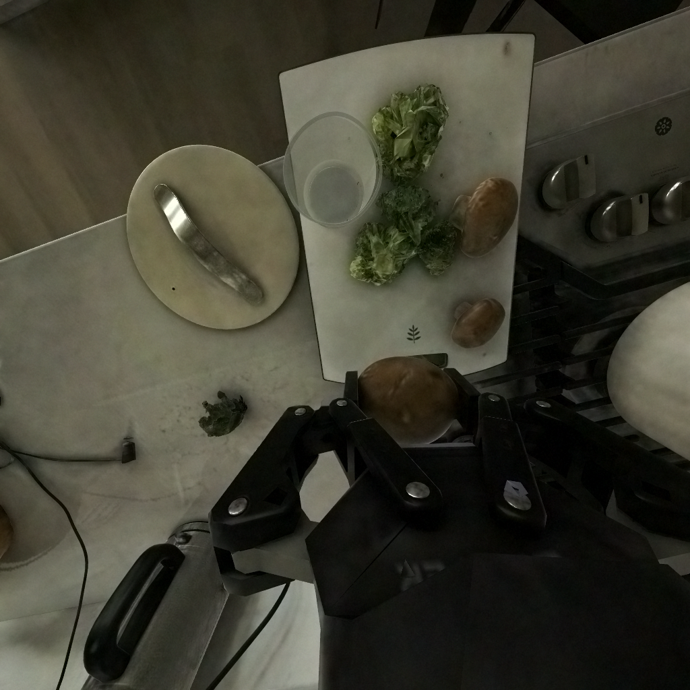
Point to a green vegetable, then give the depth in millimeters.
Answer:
(406, 153), 202 millimeters

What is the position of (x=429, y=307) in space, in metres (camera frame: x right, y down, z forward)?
(0.091, -0.040, 0.270)

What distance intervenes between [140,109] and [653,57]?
60.61 inches

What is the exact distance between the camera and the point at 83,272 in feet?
1.046

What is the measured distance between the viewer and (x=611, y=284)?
275 mm

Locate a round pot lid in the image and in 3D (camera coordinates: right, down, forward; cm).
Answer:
(179, 233), at (-17.5, -11.8, 26.6)

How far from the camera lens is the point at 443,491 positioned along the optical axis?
0.243 feet

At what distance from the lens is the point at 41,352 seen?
353 mm

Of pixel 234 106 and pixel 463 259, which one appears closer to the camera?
pixel 463 259

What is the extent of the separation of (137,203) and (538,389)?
0.550 meters

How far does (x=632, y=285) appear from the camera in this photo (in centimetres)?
27.3

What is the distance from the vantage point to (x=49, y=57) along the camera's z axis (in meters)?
0.979

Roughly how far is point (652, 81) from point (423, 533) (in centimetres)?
46.9

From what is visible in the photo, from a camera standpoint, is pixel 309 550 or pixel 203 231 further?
pixel 203 231

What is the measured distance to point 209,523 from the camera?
0.067 m

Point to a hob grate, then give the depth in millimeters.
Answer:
[550, 265], 266 millimeters

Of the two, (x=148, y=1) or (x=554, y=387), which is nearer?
(x=554, y=387)

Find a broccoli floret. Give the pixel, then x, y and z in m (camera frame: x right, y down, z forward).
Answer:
(389, 254), at (0.039, -0.080, 0.221)

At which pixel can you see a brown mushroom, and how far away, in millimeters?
(493,212), 198 millimeters

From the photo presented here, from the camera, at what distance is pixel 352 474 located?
10.0 cm

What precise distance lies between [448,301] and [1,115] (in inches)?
76.28

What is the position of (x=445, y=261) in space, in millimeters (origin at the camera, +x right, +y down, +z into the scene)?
(93, -77, 231)

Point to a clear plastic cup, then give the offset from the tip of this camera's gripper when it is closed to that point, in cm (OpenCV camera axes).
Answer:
[325, 186], offset (-5.4, -17.2, 6.7)
